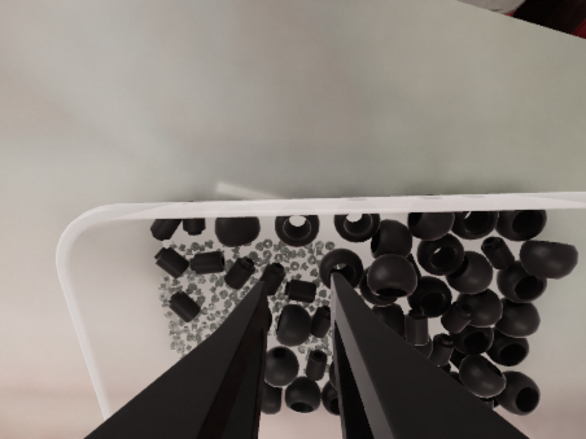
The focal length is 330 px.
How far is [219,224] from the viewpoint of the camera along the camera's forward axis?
4.85 inches

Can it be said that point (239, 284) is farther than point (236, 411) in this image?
Yes

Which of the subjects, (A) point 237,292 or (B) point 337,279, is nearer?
(B) point 337,279

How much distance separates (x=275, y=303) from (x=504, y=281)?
9.6 cm

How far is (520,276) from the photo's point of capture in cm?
12.9

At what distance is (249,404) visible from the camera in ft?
0.288

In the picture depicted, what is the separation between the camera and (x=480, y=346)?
14.1 centimetres

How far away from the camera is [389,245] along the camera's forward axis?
121mm

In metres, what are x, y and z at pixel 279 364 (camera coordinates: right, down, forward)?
(-0.006, 0.064, 0.141)

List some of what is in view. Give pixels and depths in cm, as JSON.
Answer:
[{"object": "black ring", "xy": [289, 233], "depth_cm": 13.3}, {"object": "black cylinder", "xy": [275, 273], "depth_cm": 13.2}]

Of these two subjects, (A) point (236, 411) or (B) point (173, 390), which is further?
(A) point (236, 411)

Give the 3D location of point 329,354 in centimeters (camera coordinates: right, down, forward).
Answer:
(1.8, 6.4, 15.3)

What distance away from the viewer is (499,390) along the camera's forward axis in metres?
0.131

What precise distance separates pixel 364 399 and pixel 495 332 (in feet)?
0.383

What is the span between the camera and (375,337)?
0.213 feet

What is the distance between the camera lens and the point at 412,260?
13.4 centimetres

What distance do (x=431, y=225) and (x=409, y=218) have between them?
0.014 m
